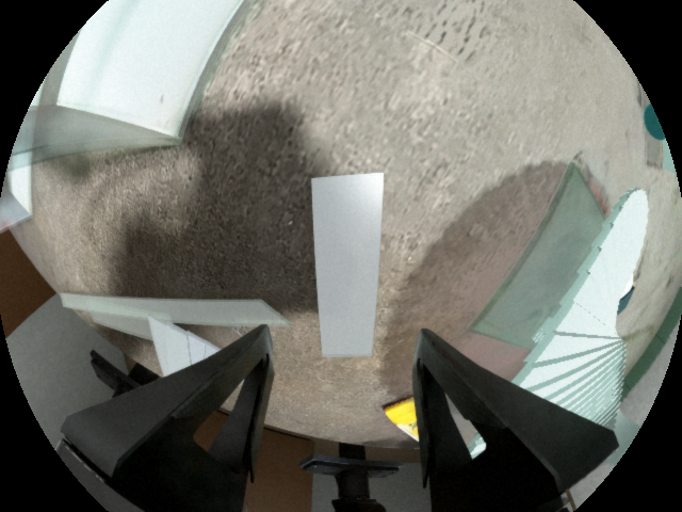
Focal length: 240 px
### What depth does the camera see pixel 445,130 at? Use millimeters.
126 millimeters.

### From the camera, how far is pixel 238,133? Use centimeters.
12.6 centimeters.

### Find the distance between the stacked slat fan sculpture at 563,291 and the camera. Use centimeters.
17.4 centimeters.

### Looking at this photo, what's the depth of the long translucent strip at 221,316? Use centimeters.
17.1 centimeters.

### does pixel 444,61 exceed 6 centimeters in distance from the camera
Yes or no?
Yes.

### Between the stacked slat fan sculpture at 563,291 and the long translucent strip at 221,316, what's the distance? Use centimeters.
33.4 centimeters.

